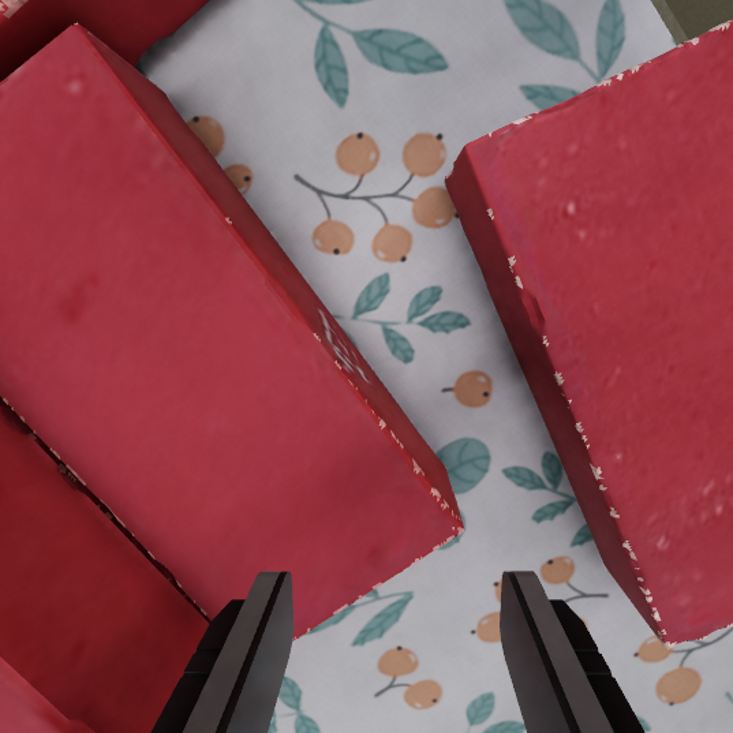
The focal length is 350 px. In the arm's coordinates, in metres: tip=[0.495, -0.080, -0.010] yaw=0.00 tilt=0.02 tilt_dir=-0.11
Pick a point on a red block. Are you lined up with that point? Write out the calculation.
Red block: at (612, 291)
Spot straight below the gripper: (393, 472)
Error right in the image ≈ 0.083 m
Error up in the image ≈ 0.073 m
Image right, in the arm's axes = (cos(yaw), sin(yaw)) = (cos(0.00), sin(0.00)) = (1.000, 0.000)
Image up, in the arm's axes = (-sin(yaw), cos(yaw)) = (0.000, 1.000)
Move = error right * image right + error up * image up = 0.083 * (1.000, 0.000) + 0.073 * (0.000, 1.000) = (0.083, 0.073) m
Goal = tip + move = (0.495, -0.080) + (0.083, 0.073) = (0.578, -0.007) m
Distance to move = sqrt(0.083^2 + 0.073^2) = 0.111 m
Lined up (within 0.02 m)? 0.111 >= 0.02, so no
